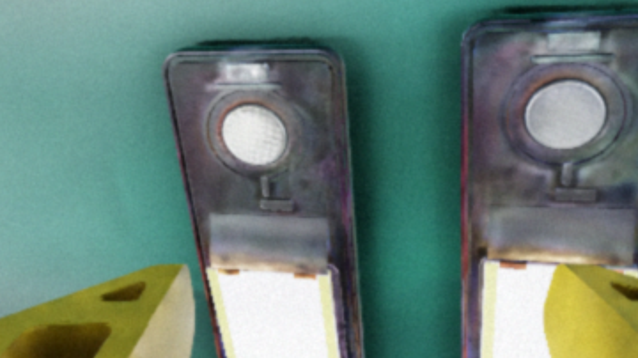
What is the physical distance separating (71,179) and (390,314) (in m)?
0.105

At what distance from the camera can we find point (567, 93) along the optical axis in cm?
14.0

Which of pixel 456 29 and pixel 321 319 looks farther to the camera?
pixel 321 319

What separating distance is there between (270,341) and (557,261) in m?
0.084

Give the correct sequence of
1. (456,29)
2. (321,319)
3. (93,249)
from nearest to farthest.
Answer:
(456,29)
(321,319)
(93,249)

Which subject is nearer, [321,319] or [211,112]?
[211,112]

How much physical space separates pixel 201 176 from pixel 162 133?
1.9 centimetres

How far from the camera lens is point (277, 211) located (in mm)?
172

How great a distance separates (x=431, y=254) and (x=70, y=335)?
116 millimetres

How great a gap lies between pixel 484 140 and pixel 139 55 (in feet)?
0.302

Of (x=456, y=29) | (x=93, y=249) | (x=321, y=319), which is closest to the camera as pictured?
(x=456, y=29)

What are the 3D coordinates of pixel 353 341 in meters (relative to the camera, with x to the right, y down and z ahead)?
(0.010, 0.047, 0.190)

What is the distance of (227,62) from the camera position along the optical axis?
6.03 inches

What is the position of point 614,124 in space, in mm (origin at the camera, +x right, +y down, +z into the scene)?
(65, -12, 141)

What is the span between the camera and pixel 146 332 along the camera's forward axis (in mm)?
81

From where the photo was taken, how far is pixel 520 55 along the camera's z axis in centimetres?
13.8

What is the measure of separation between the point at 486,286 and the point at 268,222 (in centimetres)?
5.9

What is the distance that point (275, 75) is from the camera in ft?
0.499

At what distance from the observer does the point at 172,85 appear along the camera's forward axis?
159 mm

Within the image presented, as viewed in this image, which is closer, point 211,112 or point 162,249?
point 211,112

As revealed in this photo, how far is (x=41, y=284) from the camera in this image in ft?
0.718

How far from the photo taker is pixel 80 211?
199 millimetres

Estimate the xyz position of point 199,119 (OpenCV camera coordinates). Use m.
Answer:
(-0.031, -0.015, 0.163)
